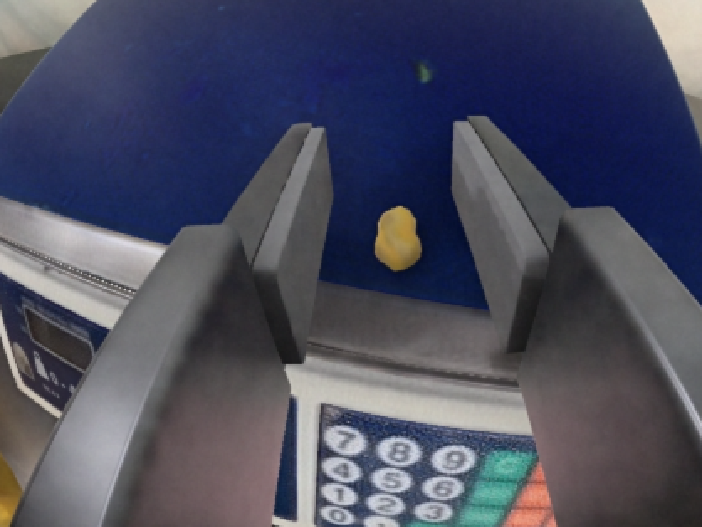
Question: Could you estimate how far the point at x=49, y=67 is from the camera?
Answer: 0.151 m

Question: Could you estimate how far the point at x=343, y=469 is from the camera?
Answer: 0.124 m

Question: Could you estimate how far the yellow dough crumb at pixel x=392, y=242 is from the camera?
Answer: 0.089 m

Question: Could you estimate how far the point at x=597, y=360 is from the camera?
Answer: 0.030 m

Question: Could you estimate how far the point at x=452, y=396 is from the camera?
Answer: 0.106 m

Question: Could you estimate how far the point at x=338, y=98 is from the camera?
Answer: 0.114 m

